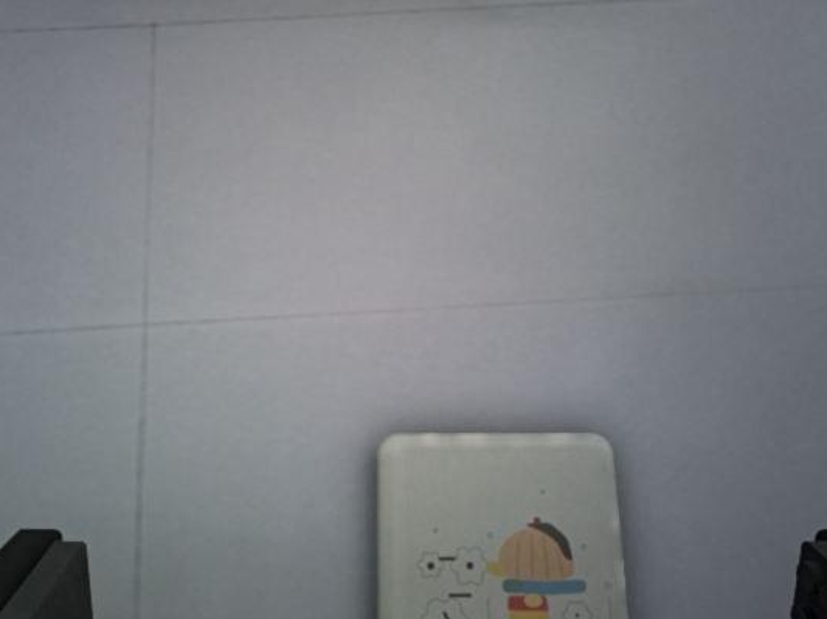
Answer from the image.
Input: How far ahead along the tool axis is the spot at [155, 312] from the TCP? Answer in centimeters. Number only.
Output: 11.0
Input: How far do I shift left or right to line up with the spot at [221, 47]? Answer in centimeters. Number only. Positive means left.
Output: 4.9
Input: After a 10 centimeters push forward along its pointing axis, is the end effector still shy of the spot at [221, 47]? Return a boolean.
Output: True
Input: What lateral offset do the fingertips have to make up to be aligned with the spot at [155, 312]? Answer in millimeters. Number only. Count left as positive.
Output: 62
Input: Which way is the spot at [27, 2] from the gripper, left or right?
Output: left
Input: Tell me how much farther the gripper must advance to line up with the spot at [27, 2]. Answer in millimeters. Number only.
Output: 156
